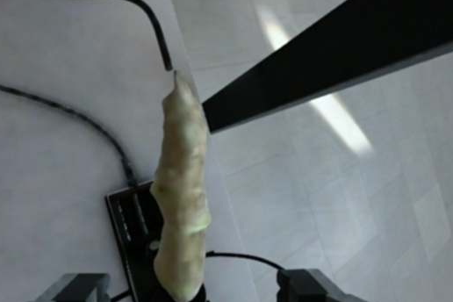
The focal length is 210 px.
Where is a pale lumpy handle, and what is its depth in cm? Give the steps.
Pixel: (184, 189)
Opposite edges: (155, 199), (206, 196)
Size in the image = √((206 − 155)² + (199 − 196)²) = 51 px
Real size ≈ 3.7 cm
Depth = focal length × real size / size in the image = 210 × 3.7 / 51 = 15.2 cm
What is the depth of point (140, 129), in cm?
27.5
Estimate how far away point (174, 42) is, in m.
0.30
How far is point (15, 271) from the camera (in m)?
0.21
